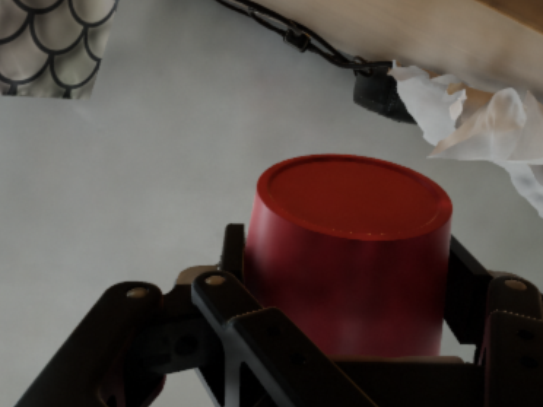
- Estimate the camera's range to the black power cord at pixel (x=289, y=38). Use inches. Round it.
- 16 in
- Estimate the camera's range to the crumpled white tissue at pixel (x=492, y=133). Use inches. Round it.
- 7 in
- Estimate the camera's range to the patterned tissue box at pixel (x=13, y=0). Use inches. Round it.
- 12 in
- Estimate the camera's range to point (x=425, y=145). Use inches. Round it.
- 25 in
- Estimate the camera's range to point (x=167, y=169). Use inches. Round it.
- 24 in
